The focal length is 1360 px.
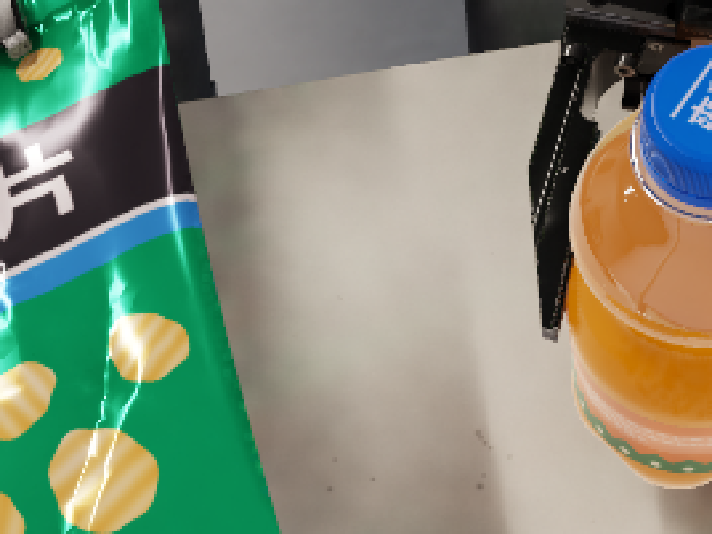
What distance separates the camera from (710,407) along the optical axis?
304 millimetres

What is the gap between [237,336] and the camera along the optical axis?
1.466 ft

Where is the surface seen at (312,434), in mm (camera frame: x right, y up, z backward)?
(-14, -53, -429)

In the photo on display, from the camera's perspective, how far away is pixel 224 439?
0.284 meters

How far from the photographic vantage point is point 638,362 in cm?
30.2

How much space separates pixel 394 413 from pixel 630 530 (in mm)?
81

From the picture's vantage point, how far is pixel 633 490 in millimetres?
407

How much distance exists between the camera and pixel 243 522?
27.6 cm

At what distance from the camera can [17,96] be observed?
1.080 feet

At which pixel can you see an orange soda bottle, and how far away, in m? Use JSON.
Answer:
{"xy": [681, 304], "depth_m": 0.267}

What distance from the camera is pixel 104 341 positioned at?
29.5 cm

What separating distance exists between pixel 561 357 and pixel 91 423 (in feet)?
0.609

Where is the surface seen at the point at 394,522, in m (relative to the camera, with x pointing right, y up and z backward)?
(0.012, -0.078, -0.413)
